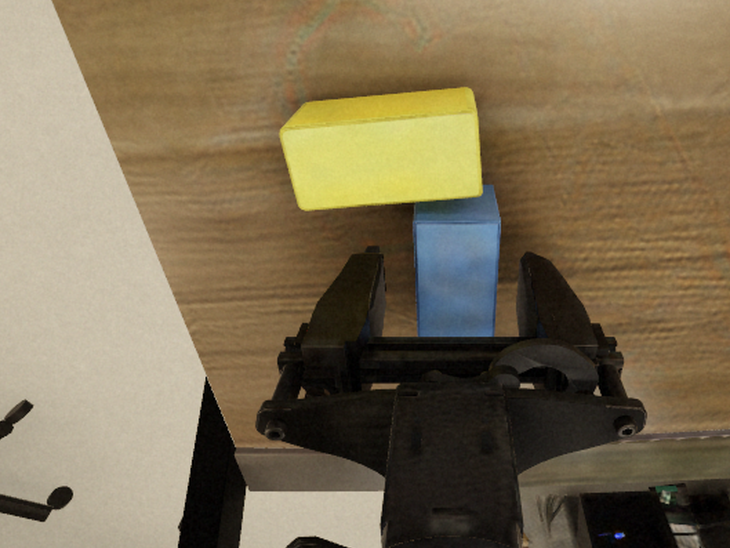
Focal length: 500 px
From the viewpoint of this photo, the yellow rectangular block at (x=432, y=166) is 6 inches away.
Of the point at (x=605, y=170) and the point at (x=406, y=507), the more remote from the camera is the point at (x=605, y=170).
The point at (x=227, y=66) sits 7 inches from the camera.
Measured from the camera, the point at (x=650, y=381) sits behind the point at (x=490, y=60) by 3 inches.
